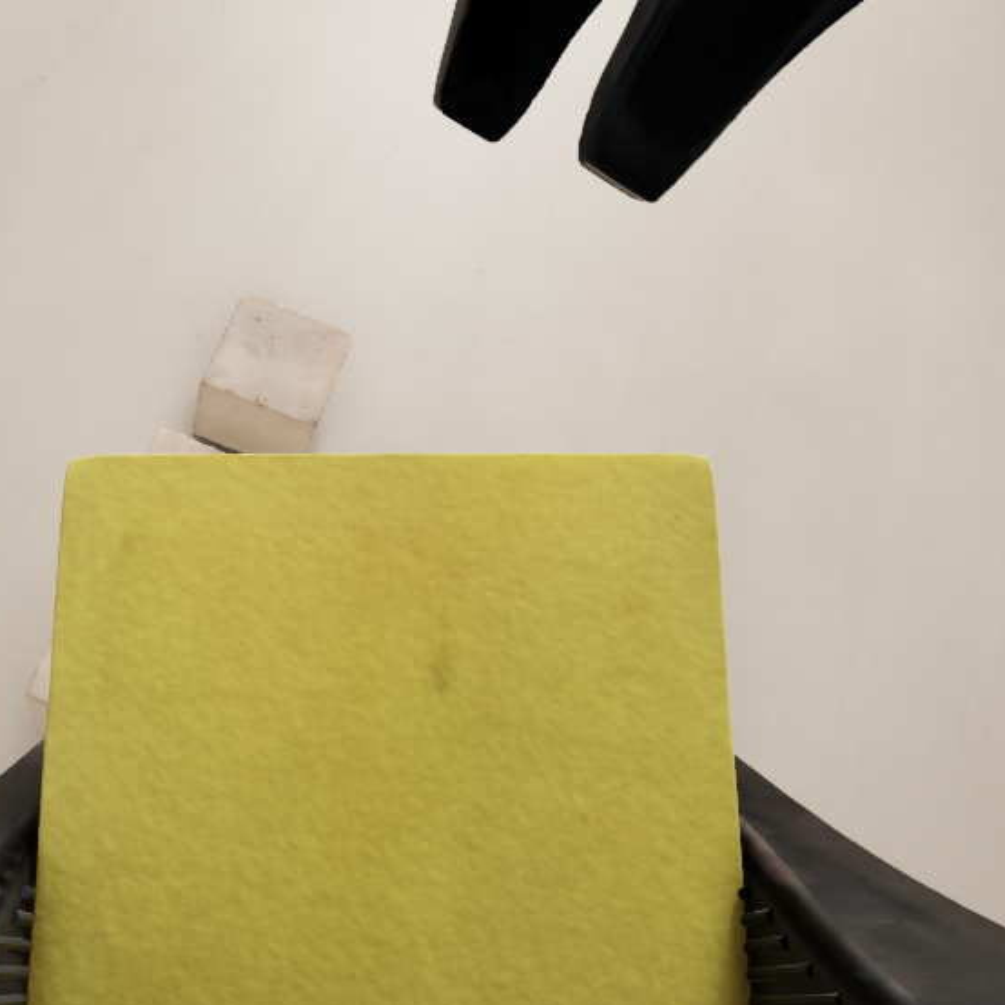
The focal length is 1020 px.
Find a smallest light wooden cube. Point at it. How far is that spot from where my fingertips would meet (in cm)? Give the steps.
Where the fingertips would meet: at (379, 783), depth ~ 12.1 cm
Smallest light wooden cube: at (249, 389), depth ~ 33.0 cm
Ahead = object depth - fingertip depth = 33.0 - 12.1 = 20.9 cm
Right of the fingertips ~ -3.7 cm
Down from the fingertips ~ -7.4 cm
Total distance = sqrt(ahead**2 + right**2 + down**2) = sqrt(20.9**2 + (-3.7)**2 + (-7.4)**2) = 22.5 cm
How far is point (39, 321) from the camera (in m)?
0.365
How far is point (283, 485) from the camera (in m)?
0.094
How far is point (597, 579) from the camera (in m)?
0.091
